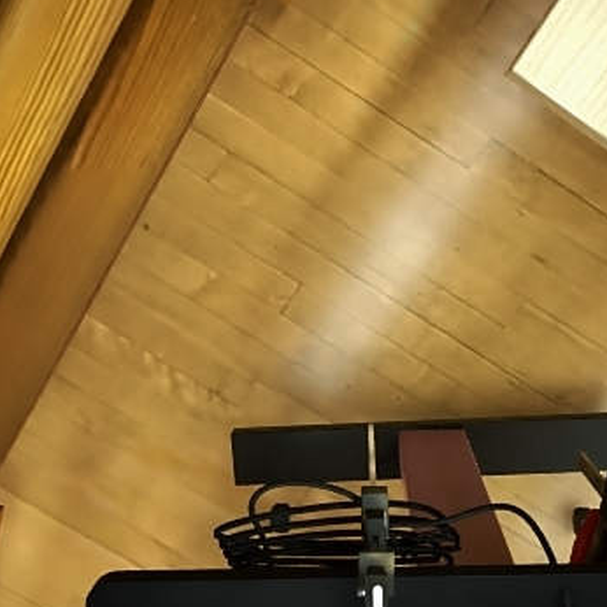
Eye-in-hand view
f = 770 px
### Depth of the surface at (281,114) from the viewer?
around 1203 millimetres

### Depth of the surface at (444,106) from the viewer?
around 1180 millimetres

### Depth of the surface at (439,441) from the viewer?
around 1114 millimetres

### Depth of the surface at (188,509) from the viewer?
around 1325 millimetres

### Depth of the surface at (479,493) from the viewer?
around 922 millimetres

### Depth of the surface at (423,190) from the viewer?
around 1203 millimetres

